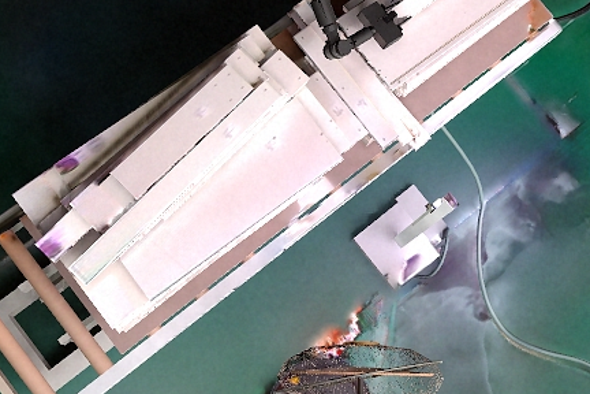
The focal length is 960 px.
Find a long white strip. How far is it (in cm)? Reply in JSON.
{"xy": [185, 178], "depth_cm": 310.9}
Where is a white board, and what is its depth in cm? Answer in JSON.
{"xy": [342, 84], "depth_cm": 351.1}
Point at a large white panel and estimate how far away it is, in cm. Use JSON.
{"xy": [287, 164], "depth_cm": 324.2}
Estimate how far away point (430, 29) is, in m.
3.52
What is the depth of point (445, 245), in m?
4.15
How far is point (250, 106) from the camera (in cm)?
320.0
